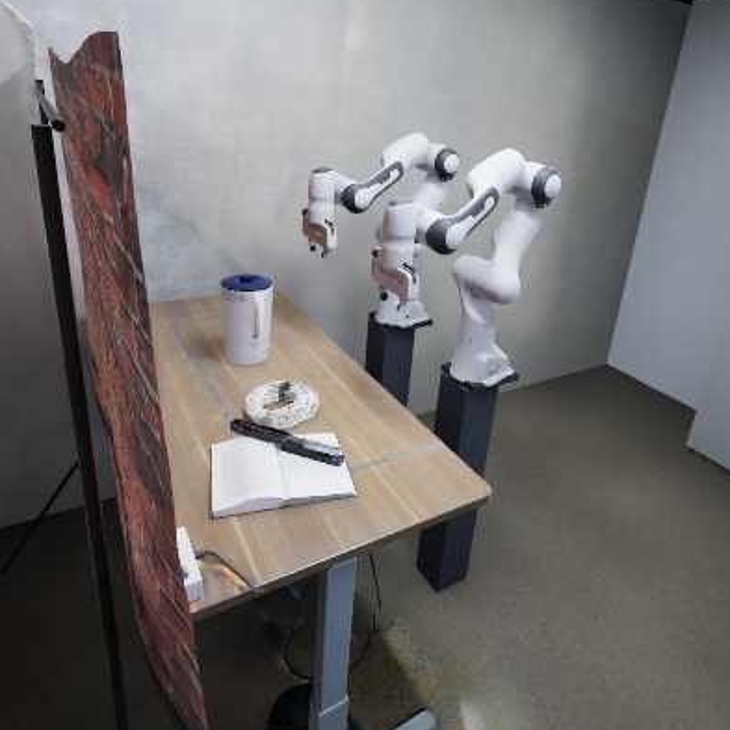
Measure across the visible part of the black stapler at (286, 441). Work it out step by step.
Physical size ≈ 28.9 cm
Edge pixels: (230, 425), (343, 459)
Size in the image = √((343 − 230)² + (459 − 425)²) = 118 px
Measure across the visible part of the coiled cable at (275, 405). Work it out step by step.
Physical size ≈ 19.6 cm
Edge pixels: (250, 416), (313, 391)
Size in the image = √((313 − 250)² + (416 − 391)²) = 68 px
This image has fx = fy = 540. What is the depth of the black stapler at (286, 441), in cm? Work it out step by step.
Depth = focal length × physical size / size in the image = 540 × 28.9 / 118 = 132.3 cm
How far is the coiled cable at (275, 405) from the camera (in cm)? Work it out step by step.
Depth = focal length × physical size / size in the image = 540 × 19.6 / 68 = 155.6 cm
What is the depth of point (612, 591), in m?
2.112
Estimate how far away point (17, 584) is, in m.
1.897
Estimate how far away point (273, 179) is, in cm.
224.5
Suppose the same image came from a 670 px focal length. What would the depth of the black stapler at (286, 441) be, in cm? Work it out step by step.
Depth = focal length × physical size / size in the image = 670 × 28.9 / 118 = 164.1 cm
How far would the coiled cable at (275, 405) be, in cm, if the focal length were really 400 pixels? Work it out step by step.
Depth = focal length × physical size / size in the image = 400 × 19.6 / 68 = 115.3 cm
